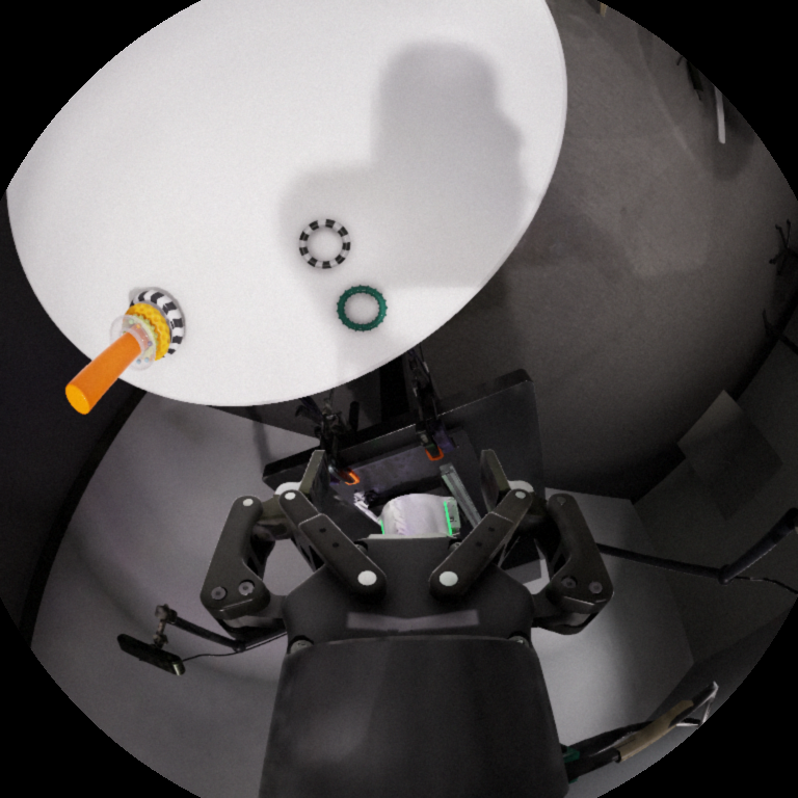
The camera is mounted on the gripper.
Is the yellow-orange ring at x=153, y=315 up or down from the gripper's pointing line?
Move the gripper up.
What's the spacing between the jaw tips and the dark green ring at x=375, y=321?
9.4 in, roughly.
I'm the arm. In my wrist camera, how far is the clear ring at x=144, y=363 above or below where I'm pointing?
Shift 1.0 in up to line up.
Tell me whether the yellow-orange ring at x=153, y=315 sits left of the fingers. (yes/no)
Yes.
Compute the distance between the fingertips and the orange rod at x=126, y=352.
It measures 13.9 in.
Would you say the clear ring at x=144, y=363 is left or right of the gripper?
Pretty sure it's left.
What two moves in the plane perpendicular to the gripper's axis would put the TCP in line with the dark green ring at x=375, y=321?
You'd move 1.3 in left and 1.7 in up.
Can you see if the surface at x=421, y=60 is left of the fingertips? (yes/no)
No.
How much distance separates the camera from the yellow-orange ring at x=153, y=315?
About 11.8 in from the camera.
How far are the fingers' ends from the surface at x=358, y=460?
About 17.1 in from the surface at x=358, y=460.
